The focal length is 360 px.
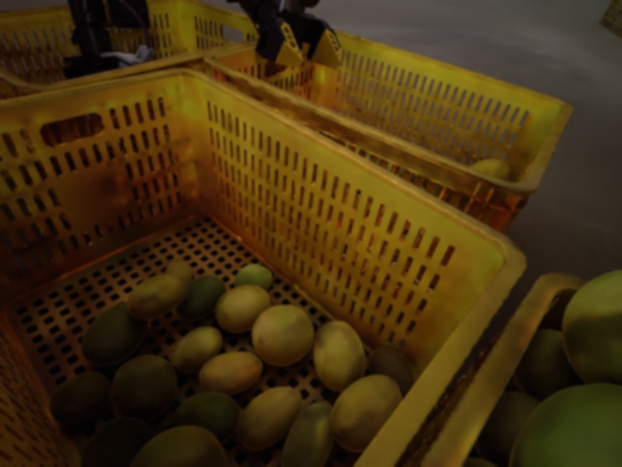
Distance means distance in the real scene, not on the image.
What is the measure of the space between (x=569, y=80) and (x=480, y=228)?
173.1cm

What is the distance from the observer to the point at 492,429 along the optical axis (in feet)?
0.72

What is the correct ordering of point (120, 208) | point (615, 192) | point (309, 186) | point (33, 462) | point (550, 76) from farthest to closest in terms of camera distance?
point (550, 76) → point (615, 192) → point (120, 208) → point (309, 186) → point (33, 462)

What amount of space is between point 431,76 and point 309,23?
24.5 centimetres

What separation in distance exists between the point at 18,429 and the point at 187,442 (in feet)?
0.39

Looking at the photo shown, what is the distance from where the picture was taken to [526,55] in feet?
5.98

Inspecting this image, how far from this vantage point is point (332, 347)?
0.42 metres

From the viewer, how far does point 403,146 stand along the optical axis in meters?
0.40

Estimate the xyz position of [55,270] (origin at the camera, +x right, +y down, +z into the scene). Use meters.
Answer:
(-0.363, 0.053, 0.506)

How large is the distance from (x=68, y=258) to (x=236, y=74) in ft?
1.16

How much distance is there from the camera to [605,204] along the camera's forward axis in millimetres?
834

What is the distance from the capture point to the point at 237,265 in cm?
56.9

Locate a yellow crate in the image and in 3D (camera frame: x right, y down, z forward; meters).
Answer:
[318, 86], at (0.018, -0.332, 0.808)

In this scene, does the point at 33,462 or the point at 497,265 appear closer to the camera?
the point at 33,462

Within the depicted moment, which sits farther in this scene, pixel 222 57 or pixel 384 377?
pixel 222 57

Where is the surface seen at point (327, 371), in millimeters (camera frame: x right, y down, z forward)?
(19, 160, 413)

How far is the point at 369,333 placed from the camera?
47.4 cm

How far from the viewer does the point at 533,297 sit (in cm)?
25.0

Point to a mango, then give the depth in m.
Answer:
(290, 325), 0.419 m
